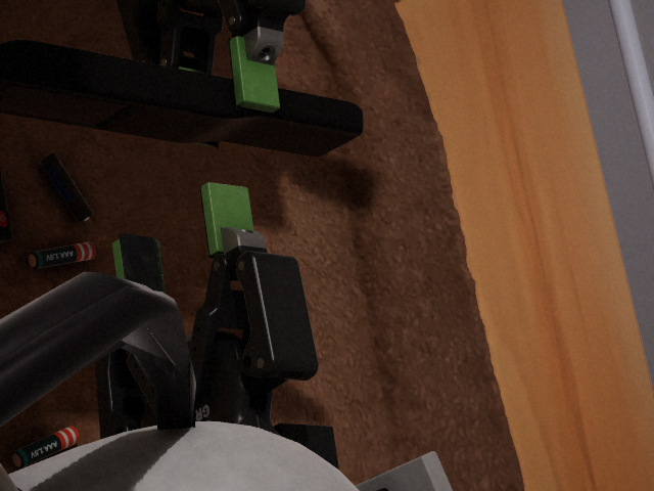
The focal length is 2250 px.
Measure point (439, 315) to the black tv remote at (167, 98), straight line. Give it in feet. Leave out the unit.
1.3
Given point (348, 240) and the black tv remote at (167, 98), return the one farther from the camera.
point (348, 240)
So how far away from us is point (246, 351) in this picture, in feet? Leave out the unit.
3.3
